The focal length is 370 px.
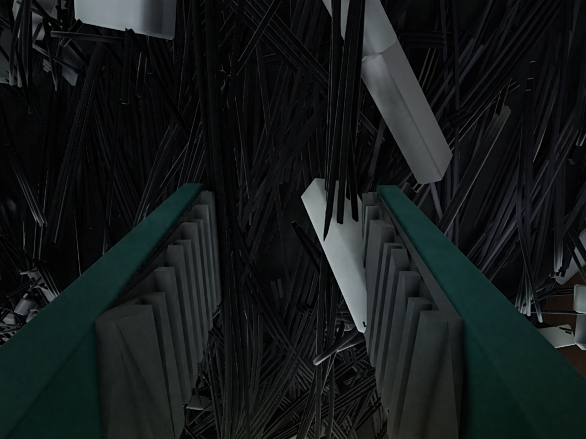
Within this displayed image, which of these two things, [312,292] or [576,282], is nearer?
[312,292]

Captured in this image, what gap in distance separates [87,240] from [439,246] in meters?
0.132

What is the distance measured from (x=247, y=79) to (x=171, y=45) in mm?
24

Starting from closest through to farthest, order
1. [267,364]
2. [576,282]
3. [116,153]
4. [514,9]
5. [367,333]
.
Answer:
[367,333] < [514,9] < [116,153] < [267,364] < [576,282]

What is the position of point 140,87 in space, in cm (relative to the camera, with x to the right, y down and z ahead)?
(-2.9, -2.5, 7.0)

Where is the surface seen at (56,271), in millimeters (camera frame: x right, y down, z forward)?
(-96, 21, 148)

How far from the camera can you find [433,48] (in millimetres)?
87

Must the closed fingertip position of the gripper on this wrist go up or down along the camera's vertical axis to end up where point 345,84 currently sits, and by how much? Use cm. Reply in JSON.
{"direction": "up", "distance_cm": 2.8}

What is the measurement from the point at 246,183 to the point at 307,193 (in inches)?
0.81

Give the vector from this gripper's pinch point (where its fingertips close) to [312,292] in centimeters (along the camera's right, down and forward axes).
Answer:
(0.7, 1.8, 2.8)

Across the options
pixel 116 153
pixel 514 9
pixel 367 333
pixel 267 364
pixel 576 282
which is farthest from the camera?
pixel 576 282

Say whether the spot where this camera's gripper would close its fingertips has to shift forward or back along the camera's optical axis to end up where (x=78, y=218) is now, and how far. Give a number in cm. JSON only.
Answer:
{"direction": "forward", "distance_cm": 5.9}

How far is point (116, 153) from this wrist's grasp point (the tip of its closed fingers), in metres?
0.068

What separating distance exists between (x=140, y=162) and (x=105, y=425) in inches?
3.22

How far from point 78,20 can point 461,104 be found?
3.78 inches

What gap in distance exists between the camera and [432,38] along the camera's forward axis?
0.276 feet

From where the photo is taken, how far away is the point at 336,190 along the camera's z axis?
8.0 centimetres

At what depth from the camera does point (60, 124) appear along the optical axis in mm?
158

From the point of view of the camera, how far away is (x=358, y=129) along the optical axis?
3.54 inches

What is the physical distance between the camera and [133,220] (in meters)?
0.115

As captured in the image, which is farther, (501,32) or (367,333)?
(501,32)

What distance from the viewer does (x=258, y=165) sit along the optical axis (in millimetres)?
93

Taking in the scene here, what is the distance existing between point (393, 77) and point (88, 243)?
122 millimetres

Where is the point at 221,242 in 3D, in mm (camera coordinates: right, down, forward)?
(-14, 5, 74)

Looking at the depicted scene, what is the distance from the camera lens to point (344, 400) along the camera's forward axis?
16.6cm

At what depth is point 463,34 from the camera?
0.085 m

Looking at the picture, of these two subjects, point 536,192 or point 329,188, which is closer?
point 329,188
